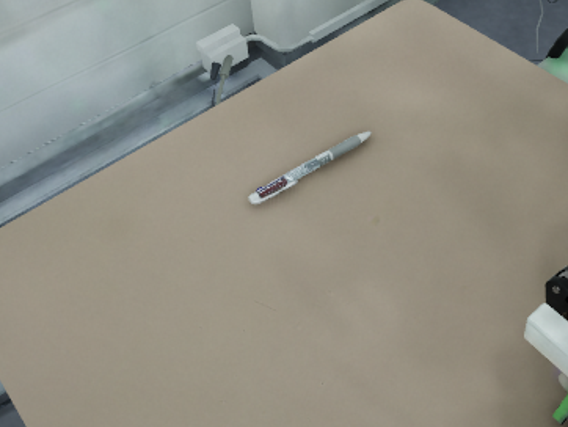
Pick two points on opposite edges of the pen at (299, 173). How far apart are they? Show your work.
Real size ≈ 13.9 cm
Opposite edges: (249, 201), (368, 136)
Apparent size = √((368 - 249)² + (201 - 136)²) = 136 px
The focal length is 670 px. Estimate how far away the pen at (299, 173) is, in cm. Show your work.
Distance from the camera = focal length · real size / apparent size = 670 · 13.9 / 136 = 68.5 cm
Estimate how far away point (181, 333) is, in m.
0.54
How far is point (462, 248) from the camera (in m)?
0.59
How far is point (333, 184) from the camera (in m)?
0.65
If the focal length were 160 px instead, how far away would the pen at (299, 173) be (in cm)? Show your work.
Distance from the camera = focal length · real size / apparent size = 160 · 13.9 / 136 = 16.4 cm
